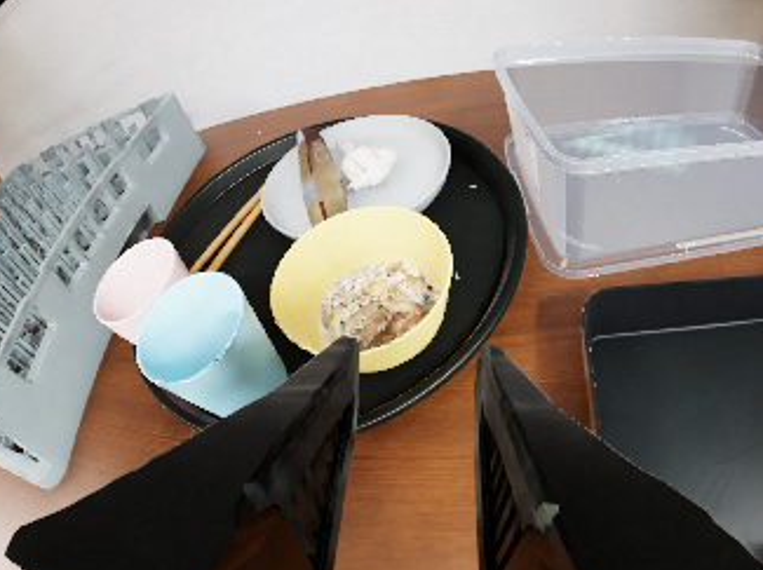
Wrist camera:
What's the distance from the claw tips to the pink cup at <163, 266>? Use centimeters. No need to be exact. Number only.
27

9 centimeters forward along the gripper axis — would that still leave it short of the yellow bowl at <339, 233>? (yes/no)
Yes

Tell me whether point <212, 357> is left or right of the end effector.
left

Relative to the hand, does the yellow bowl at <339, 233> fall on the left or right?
left

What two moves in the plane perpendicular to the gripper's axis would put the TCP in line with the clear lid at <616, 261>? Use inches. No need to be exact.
6 right, 3 down

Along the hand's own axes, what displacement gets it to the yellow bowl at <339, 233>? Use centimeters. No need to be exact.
6 left, 6 down, 20 forward

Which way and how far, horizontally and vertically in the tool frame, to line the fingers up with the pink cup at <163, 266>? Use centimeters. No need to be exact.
20 left, 7 down

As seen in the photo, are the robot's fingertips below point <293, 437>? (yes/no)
No

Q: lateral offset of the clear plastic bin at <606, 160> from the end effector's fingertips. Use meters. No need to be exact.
0.10 right

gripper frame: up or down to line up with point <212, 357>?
down

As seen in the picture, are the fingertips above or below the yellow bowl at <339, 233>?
Below

